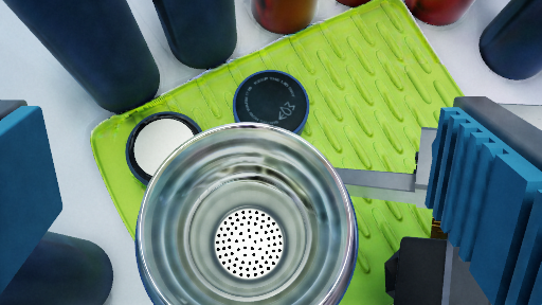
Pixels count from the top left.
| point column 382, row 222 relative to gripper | right: 10.5 centimetres; down: 17.0 centimetres; forward: 23.2 centimetres |
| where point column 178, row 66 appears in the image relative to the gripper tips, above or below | above |
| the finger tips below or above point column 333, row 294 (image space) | above |
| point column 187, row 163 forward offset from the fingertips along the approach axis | 3.3 centimetres |
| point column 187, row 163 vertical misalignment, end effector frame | down: 1.7 centimetres |
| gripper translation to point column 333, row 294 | right: 2.3 centimetres; down: 5.0 centimetres; forward: 1.8 centimetres |
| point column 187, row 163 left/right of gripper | left |
